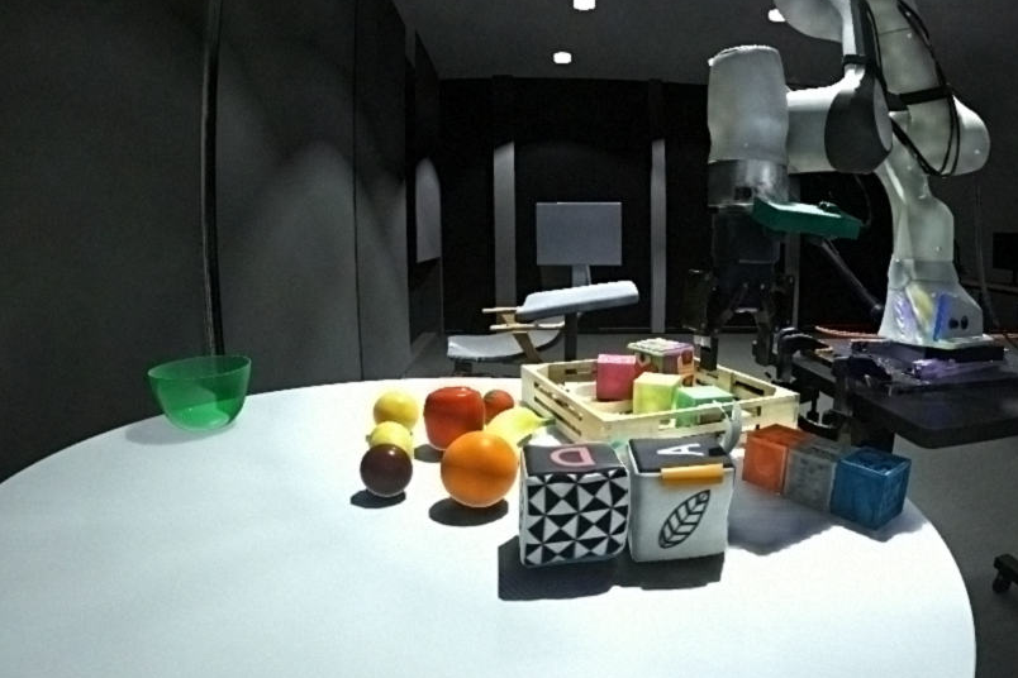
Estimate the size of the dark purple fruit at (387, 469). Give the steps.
Real span ≈ 5.1 cm
Edges: (359, 469), (412, 469)
Span in the image = 412 - 359 = 53 px
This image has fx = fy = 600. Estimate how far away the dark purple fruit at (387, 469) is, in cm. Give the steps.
Distance = focal length · real span / span in the image = 600 · 5.1 / 53 = 57.7 cm
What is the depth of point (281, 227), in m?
1.805
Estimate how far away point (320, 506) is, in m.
0.534
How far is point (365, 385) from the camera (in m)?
1.005
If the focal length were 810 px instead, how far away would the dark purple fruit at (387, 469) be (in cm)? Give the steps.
Distance = focal length · real span / span in the image = 810 · 5.1 / 53 = 77.9 cm
